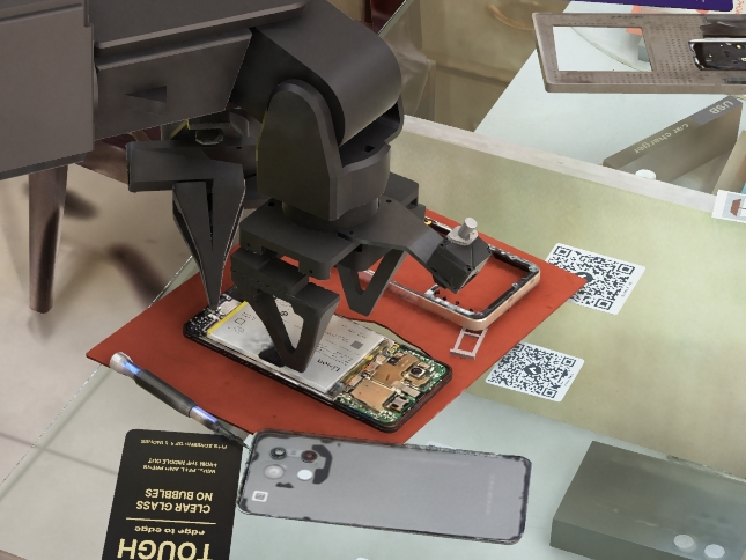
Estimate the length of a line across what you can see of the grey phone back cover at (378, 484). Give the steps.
Real size ≈ 16.6 cm
Endpoints: (244, 468), (528, 502)
Size in the image = √((528 - 244)² + (502 - 468)²) = 286 px
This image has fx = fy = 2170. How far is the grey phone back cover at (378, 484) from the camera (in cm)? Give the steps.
Distance from the camera = focal length · real size / size in the image = 2170 · 16.6 / 286 = 126.0 cm
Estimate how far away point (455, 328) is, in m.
1.384
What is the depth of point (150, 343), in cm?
136.7
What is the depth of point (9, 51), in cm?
111.3
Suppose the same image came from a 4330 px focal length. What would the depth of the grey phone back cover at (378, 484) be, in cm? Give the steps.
Distance from the camera = focal length · real size / size in the image = 4330 · 16.6 / 286 = 251.3 cm
